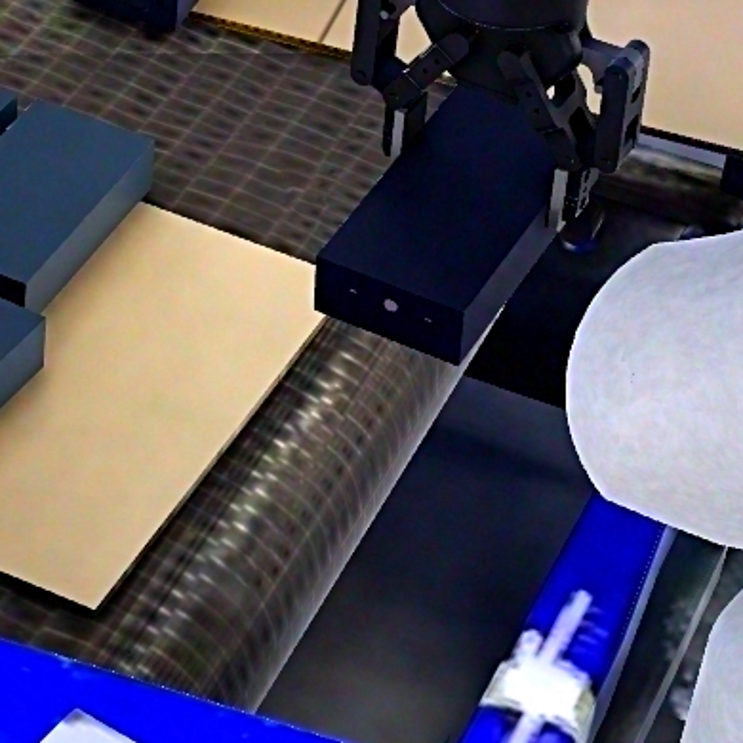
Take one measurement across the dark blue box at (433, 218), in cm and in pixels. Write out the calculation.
True size ≈ 8.4 cm
Edges: (379, 177), (519, 283)
Size in the image = sqrt((519 - 379)^2 + (283 - 177)^2) = 176 px
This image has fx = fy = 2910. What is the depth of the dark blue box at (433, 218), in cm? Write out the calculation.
Distance = focal length * true size / size in the image = 2910 * 8.4 / 176 = 138.9 cm
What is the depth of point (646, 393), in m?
1.00
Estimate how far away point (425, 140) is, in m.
1.40
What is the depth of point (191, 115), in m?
1.74
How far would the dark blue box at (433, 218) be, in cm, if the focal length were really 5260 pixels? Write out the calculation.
Distance = focal length * true size / size in the image = 5260 * 8.4 / 176 = 251.0 cm
